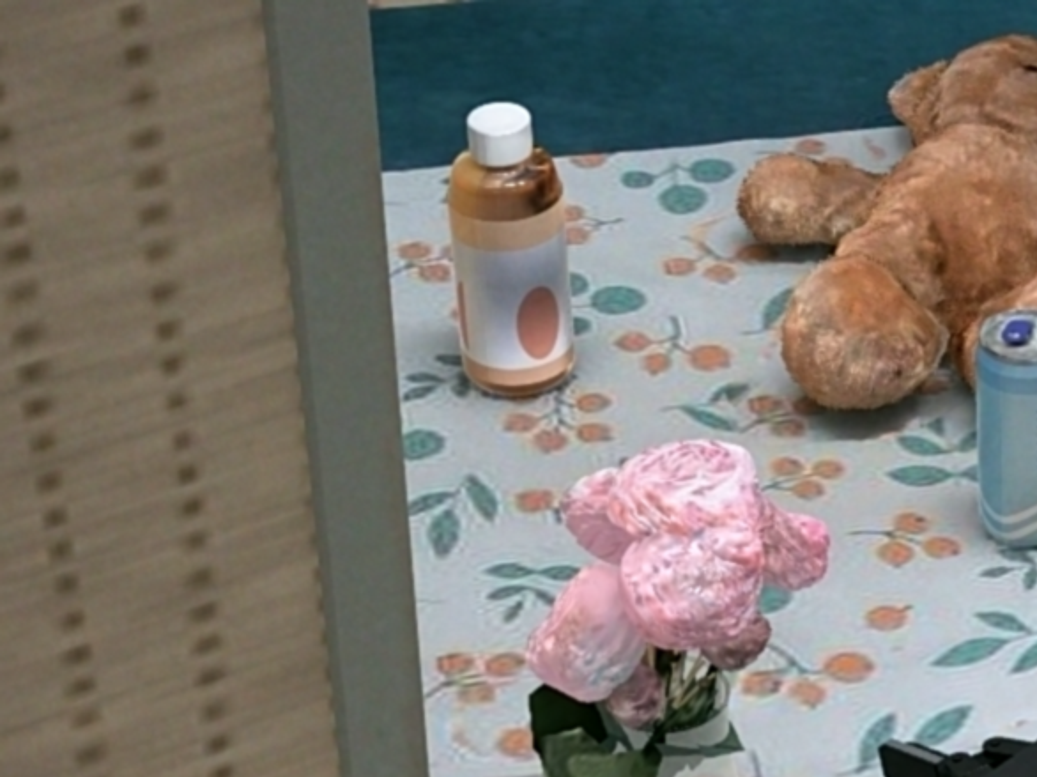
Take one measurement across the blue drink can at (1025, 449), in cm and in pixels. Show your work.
Actual size ≈ 13.6 cm
Opposite edges: (1025, 307), (1025, 544)
Size in the image = 544 − 307 = 237 px
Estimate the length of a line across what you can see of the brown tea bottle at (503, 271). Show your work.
Actual size ≈ 6.7 cm
Opposite edges: (455, 275), (567, 266)
Size in the image = √((567 − 455)² + (275 − 266)²) = 112 px
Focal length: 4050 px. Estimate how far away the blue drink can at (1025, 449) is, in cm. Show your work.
Distance from the camera = focal length × actual size ÷ size in the image = 4050 × 13.6 ÷ 237 = 232.4 cm
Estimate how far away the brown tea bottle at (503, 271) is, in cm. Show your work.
Distance from the camera = focal length × actual size ÷ size in the image = 4050 × 6.7 ÷ 112 = 242.3 cm
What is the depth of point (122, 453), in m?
1.29
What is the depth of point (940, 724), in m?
2.19
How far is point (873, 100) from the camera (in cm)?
273.5
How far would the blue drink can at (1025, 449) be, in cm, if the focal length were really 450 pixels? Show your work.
Distance from the camera = focal length × actual size ÷ size in the image = 450 × 13.6 ÷ 237 = 25.8 cm
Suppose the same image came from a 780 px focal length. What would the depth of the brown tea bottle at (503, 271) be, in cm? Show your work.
Distance from the camera = focal length × actual size ÷ size in the image = 780 × 6.7 ÷ 112 = 46.7 cm
